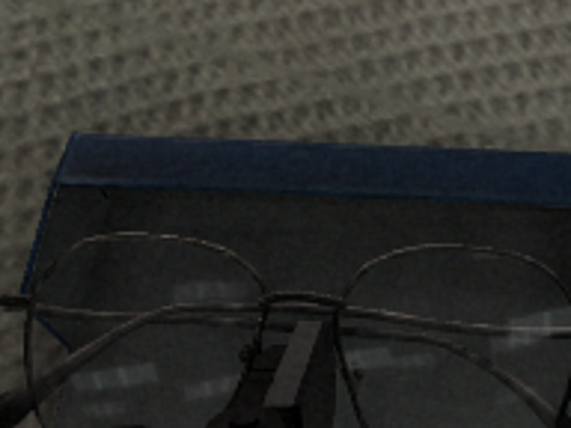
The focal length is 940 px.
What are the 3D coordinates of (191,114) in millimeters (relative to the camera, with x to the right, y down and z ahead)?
(-30, -33, 316)

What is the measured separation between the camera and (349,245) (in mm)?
284

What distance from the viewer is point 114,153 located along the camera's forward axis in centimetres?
27.1

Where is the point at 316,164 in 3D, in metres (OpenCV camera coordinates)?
(0.009, -0.014, 0.261)

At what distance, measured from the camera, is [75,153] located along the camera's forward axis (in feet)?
0.895

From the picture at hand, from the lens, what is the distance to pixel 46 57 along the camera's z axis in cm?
33.3

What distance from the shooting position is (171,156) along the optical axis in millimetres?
268

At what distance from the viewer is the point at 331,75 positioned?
31.7cm

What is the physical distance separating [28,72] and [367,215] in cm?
12.6

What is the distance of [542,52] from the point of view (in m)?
0.311

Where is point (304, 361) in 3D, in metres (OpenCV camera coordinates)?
(0.004, 0.027, 0.179)

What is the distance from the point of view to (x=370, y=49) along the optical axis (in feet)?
1.050

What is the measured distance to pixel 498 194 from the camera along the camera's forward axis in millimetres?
249
